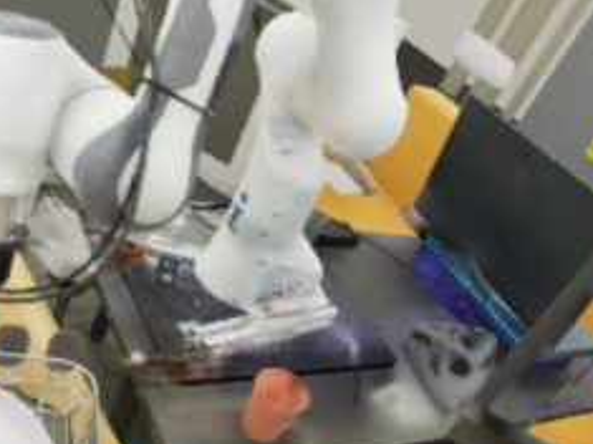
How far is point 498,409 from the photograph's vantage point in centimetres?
115.7

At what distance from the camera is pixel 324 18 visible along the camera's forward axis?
0.763 m

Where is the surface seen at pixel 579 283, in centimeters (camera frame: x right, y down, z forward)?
(41.3, 9.3, 92.4)

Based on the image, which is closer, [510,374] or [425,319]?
[510,374]

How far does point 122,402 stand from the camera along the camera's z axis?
109.6 centimetres

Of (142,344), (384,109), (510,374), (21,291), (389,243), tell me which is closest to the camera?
(21,291)

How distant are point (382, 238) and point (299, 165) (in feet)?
2.419

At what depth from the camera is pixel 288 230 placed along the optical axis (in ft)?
3.000

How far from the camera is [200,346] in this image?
87.6 cm

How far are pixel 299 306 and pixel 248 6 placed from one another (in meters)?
0.557

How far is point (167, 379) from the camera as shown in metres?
0.867

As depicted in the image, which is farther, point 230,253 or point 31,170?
point 230,253

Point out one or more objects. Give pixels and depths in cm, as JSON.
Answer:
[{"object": "red cup", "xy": [288, 392], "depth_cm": 86.6}, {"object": "dish rack", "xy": [13, 351], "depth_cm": 72.1}]

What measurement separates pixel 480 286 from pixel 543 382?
24.9 centimetres

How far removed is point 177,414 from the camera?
82.1 cm

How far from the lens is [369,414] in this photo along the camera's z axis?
3.239 feet

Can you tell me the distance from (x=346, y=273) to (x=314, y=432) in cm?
49.5

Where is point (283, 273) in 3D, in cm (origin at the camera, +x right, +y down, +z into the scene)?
(-1.8, 8.0, 95.0)
